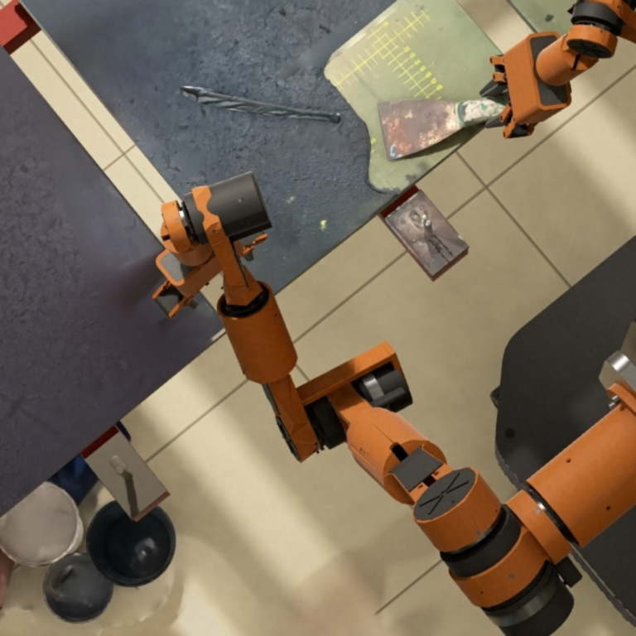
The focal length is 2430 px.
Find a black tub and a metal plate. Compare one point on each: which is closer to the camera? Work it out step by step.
Black tub: pixel (149, 553), depth ≈ 361.8 cm
Metal plate: pixel (430, 248), depth ≈ 284.1 cm
Compare the depths: 284.1 < 361.8
Closer to the camera: metal plate
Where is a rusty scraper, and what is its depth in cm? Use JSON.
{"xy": [410, 131], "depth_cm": 284.1}
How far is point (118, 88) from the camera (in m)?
2.879
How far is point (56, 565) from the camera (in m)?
3.594
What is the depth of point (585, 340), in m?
3.259
